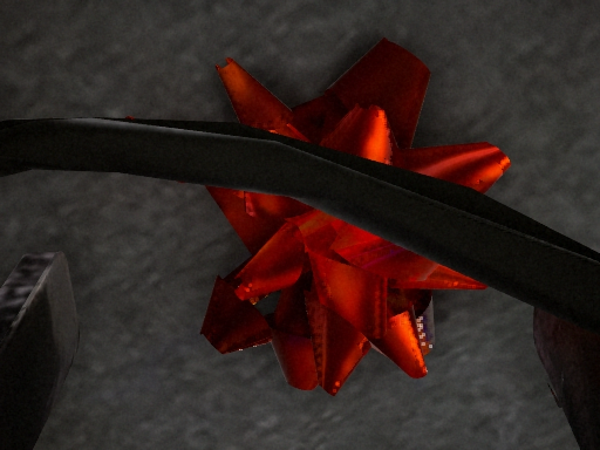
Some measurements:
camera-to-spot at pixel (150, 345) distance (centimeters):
16.1
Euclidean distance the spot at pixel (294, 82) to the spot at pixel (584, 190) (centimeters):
6.3
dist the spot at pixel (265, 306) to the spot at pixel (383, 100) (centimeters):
5.5
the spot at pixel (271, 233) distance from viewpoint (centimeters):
14.7
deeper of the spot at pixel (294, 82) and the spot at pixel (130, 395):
spot at pixel (130, 395)
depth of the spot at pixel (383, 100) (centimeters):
12.6
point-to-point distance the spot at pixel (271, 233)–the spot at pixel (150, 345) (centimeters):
4.1
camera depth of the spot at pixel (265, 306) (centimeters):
15.7
